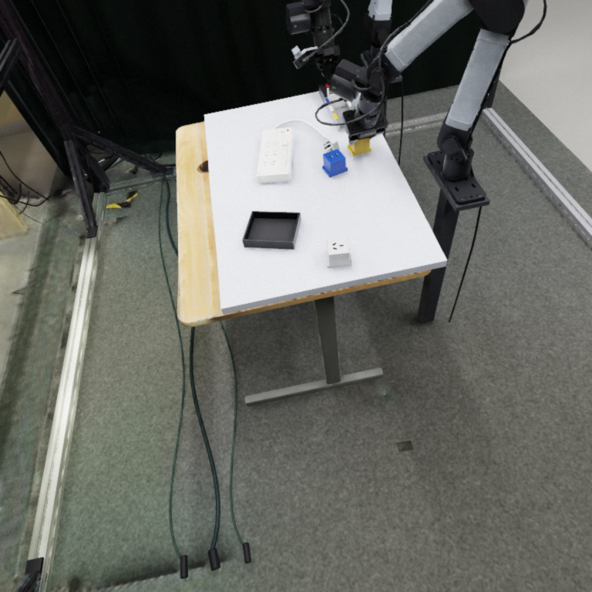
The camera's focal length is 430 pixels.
Which is at less depth: the blue block @ (337, 158) or pixel (175, 319)? Answer in a sentence.
The blue block @ (337, 158) sits closer.
What's the depth to the socket @ (342, 255)? Round it. Tell me briefly.
Depth: 3ft.
Please report the distance between the lens and the tray @ (268, 235). Round it. Answer in a sentence.
It's roughly 3ft from the lens.
Who's closer to the camera, the white power strip @ (274, 159) or pixel (286, 372)? Answer in a sentence.
The white power strip @ (274, 159) sits closer.
How far back from the lens is pixel (586, 126)? Round it. Tell me briefly.
Roughly 7ft.
Of pixel (140, 6) and pixel (215, 477), which is a longer way from the camera? Answer in a sentence.
The more distant is pixel (140, 6).
